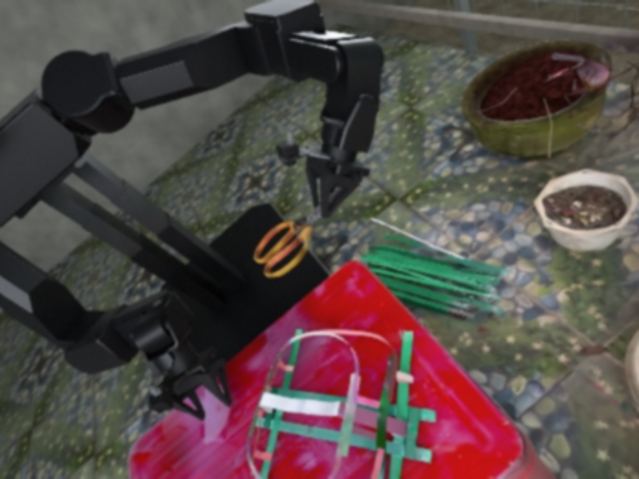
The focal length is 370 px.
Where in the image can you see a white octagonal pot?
[561,235]

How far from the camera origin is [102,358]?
73.4cm

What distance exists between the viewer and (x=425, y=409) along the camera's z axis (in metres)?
0.54

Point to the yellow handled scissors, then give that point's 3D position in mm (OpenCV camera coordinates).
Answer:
(297, 223), at (-38, -26, 631)

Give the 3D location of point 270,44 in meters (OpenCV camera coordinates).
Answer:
(-0.083, -0.328, 0.624)

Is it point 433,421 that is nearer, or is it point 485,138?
point 433,421

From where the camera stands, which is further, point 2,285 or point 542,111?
point 542,111

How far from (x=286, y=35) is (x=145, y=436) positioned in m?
0.81

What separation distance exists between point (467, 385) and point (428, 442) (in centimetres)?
9.5

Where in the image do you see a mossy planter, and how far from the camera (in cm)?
(499, 110), 127.5 cm

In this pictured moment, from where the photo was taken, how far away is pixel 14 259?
2.407 feet

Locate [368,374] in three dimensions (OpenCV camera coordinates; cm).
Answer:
(8.1, 22.1, 60.7)

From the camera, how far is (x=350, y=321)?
26.77 inches

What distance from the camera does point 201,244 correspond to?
3.654 ft

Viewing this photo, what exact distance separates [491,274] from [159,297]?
2.945 ft

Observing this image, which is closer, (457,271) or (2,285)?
(2,285)

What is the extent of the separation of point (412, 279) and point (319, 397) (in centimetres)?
67.1

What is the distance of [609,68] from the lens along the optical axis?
108.2 cm

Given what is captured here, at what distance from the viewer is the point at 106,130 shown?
73.8 centimetres

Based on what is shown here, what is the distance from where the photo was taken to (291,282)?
115.3 cm
